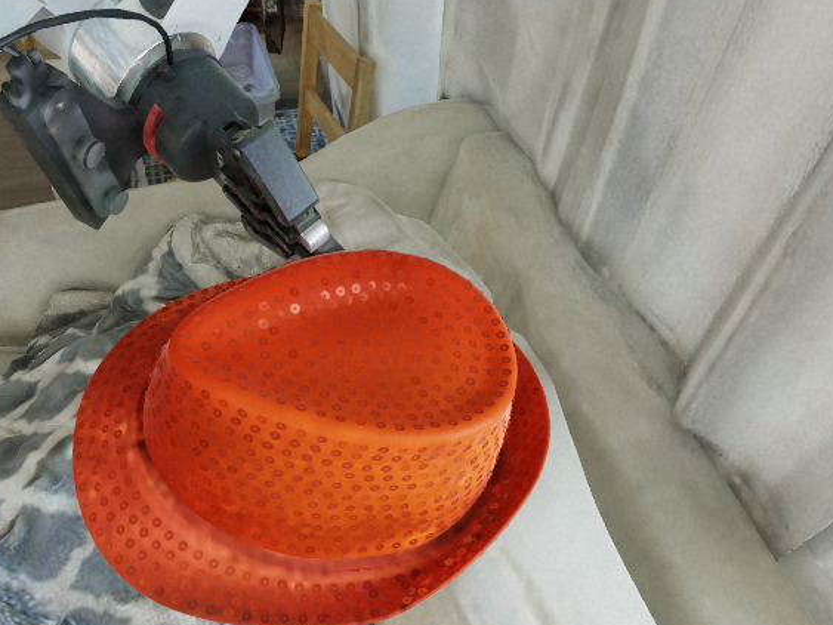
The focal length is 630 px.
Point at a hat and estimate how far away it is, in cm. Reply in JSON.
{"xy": [274, 449], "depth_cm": 26.4}
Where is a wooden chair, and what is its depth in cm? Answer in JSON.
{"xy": [345, 55], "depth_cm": 116.0}
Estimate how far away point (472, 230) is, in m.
0.886
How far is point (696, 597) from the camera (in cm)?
51.1
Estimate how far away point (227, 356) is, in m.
0.274
